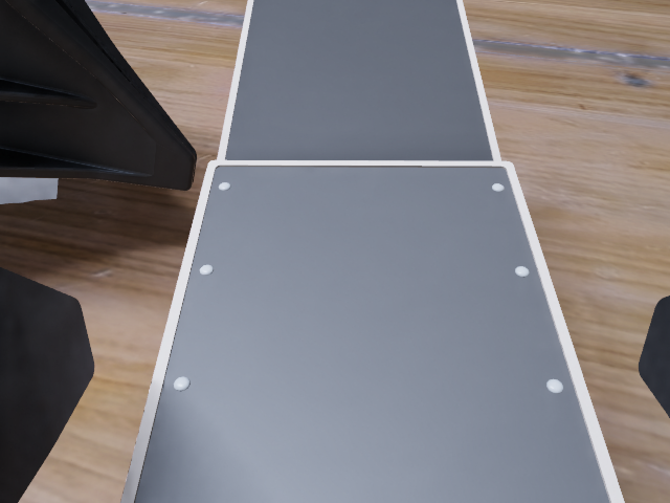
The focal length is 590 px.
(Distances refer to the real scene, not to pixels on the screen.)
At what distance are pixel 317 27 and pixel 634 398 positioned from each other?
129 mm

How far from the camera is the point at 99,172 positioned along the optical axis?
0.580ft

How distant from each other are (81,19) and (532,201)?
6.42 inches

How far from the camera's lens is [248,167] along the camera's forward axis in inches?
4.64

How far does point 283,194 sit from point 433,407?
5.1 centimetres

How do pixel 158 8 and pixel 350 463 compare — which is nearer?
pixel 350 463

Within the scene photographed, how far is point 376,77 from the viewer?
0.15 m

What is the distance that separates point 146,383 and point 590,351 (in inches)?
4.82

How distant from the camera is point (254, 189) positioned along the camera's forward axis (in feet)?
0.37

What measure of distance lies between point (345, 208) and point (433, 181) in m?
0.02

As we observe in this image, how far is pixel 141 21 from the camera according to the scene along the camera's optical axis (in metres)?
0.39

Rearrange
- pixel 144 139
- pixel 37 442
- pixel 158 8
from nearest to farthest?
pixel 37 442
pixel 144 139
pixel 158 8

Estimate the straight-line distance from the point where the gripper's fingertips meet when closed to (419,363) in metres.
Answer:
0.01

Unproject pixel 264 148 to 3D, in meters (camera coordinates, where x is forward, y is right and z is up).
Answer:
(0.130, -0.016, 0.023)

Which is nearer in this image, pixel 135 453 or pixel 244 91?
pixel 135 453

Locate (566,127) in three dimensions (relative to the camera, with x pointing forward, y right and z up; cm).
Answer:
(27.0, 10.6, 5.7)

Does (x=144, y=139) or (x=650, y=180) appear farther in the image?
(x=650, y=180)

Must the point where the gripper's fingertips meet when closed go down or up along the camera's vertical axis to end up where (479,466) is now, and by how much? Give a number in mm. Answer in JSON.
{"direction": "down", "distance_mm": 17}

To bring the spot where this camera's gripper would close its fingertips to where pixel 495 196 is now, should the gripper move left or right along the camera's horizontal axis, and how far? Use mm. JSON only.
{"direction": "right", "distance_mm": 26}

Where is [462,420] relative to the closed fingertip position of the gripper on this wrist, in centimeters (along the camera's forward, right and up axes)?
(0.3, 1.3, -1.2)

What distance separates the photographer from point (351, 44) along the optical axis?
155mm

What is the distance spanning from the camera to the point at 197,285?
96 millimetres

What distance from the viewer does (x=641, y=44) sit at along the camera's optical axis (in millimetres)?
353

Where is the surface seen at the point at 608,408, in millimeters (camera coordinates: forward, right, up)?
(151, 70, -40)

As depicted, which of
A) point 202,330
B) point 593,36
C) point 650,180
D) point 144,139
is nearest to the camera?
point 202,330

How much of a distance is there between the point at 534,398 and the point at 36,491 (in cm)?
11.3

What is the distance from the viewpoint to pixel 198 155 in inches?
9.86
